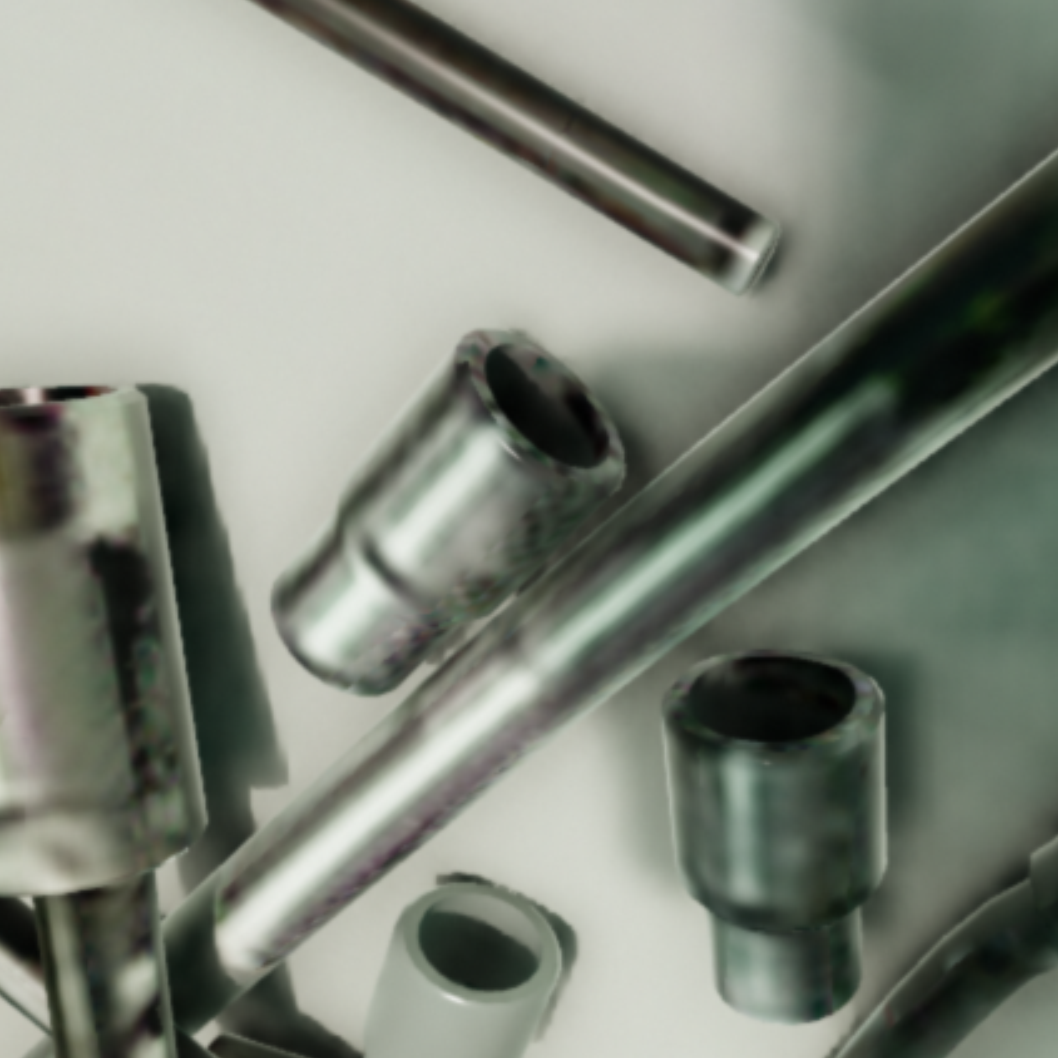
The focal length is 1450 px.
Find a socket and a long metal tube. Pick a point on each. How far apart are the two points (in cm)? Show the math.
Socket: pixel (813, 826), depth ≈ 15.1 cm
Long metal tube: pixel (868, 404), depth ≈ 13.5 cm
Difference in the image plane ≈ 4.1 cm
Depth difference = 15.1 - 13.5 = 1.6 cm
Distance = sqrt(difference in the image plane^2 + depth difference^2) = sqrt(4.1^2 + 1.6^2) = 4.4 cm
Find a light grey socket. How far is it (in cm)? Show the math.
Location: (432, 1021)
Edge pixels: (374, 992), (523, 1056)
Size in the image = sqrt((523 - 374)^2 + (1056 - 992)^2) = 162 px
True size ≈ 2.1 cm
Depth = focal length * true size / size in the image = 1450 * 2.1 / 162 = 18.8 cm
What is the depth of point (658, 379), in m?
0.156
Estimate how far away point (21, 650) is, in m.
0.153
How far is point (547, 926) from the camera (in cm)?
19.2
